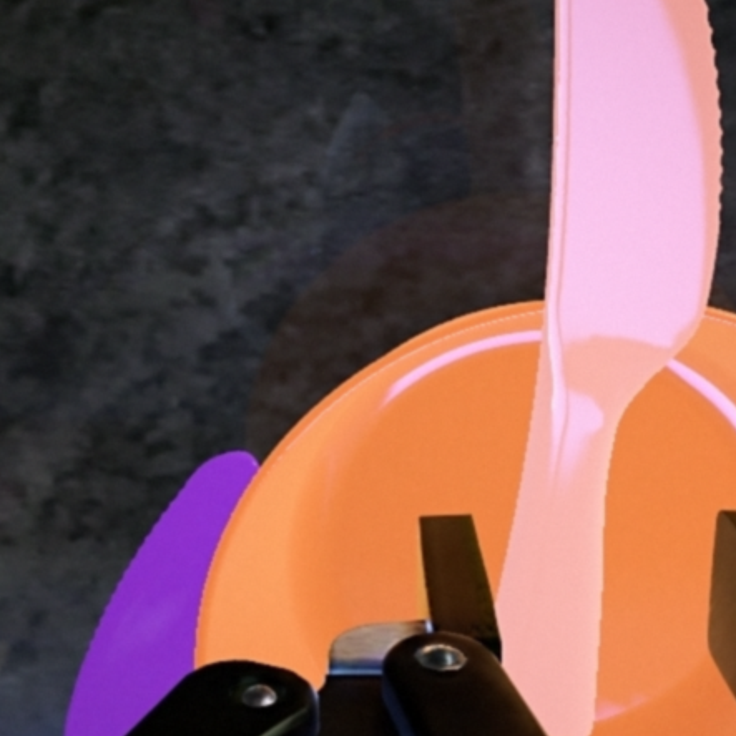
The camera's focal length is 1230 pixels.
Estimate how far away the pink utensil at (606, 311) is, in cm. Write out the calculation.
True size ≈ 2.2 cm
Edges: (545, 307), (700, 319)
Size in the image = √((700 − 545)² + (319 − 307)²) = 155 px
Depth = focal length × true size ÷ size in the image = 1230 × 2.2 ÷ 155 = 17.5 cm
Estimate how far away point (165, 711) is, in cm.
11.3
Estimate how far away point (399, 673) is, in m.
0.119
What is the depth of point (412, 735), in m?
0.111
